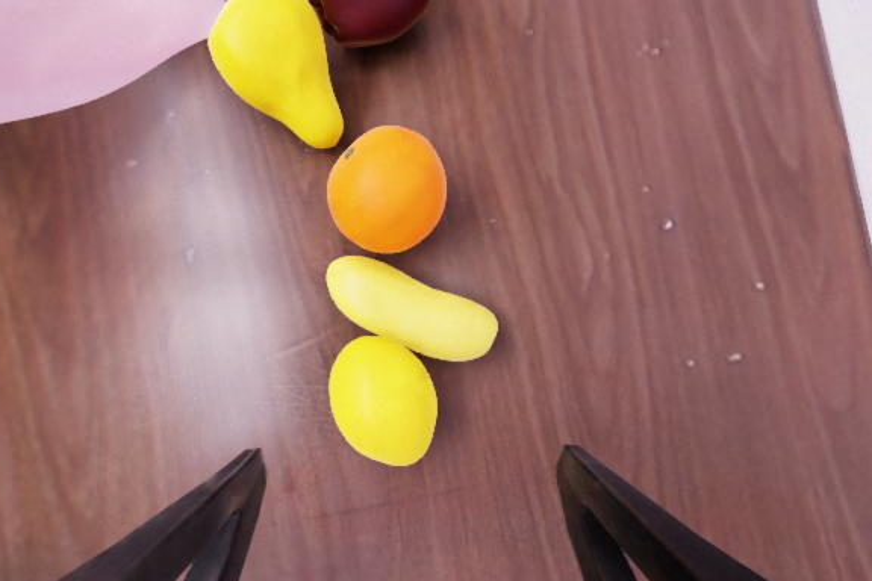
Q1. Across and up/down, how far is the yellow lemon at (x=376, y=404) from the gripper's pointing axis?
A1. The alignment correction needed for the yellow lemon at (x=376, y=404) in the gripper's own frame is 0.018 m left and 0.031 m down.

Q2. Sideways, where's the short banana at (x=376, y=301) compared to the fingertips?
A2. 0.020 m left to line up with the short banana at (x=376, y=301).

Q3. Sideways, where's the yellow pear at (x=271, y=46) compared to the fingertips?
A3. 0.075 m left to line up with the yellow pear at (x=271, y=46).

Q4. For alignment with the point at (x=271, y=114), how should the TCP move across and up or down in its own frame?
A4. The sideways and vertical offset from the gripper's axis to the point at (x=271, y=114) is 0.091 m left and 0.111 m up.

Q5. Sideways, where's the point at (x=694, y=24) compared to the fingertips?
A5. 0.224 m right to line up with the point at (x=694, y=24).

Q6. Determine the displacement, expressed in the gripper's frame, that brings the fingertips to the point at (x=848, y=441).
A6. Measured from the fingertips in the gripper's frame, the point at (x=848, y=441) lies 0.337 m right, 0.112 m down and 0.101 m forward.

